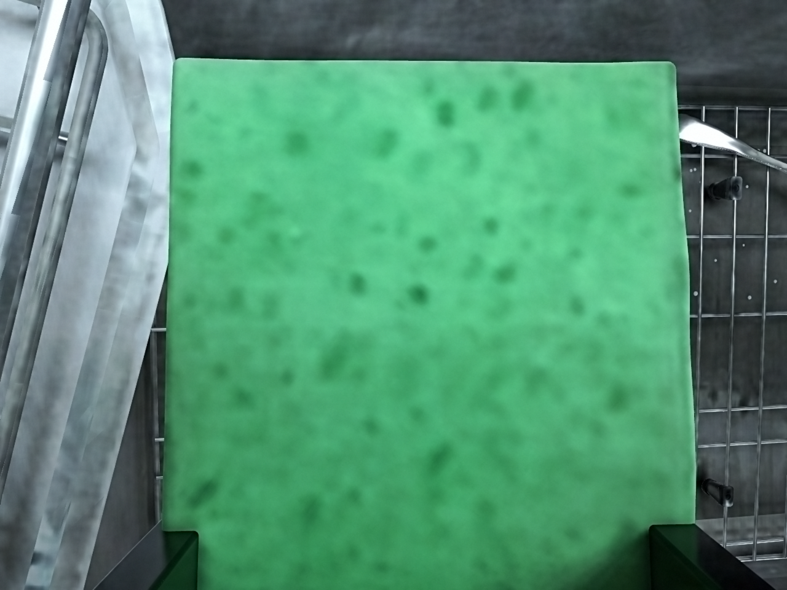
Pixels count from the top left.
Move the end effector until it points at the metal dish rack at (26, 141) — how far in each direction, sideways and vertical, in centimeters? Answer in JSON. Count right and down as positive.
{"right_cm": -7.9, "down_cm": -7.2}

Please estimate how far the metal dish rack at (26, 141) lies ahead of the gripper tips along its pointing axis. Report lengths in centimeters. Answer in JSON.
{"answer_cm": 3.5}

